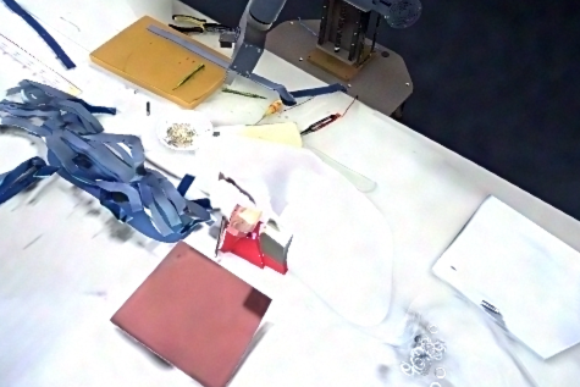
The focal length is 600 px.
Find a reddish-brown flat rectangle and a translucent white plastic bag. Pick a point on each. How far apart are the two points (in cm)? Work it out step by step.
Reddish-brown flat rectangle: pixel (200, 308), depth: about 99.3 cm
Translucent white plastic bag: pixel (346, 245), depth: about 104.9 cm
Offset in the image plane: about 26.4 cm
Depth offset = 104.9 - 99.3 = 5.6 cm
Straight-line distance = sqrt(offset in the image plane^2 + depth offset^2) = sqrt(26.4^2 + 5.6^2) = 27.0 cm
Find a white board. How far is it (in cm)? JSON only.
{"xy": [541, 289], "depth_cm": 105.8}
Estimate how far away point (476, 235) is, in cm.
112.1
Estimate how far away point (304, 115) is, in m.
1.295
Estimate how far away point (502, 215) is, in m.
1.155
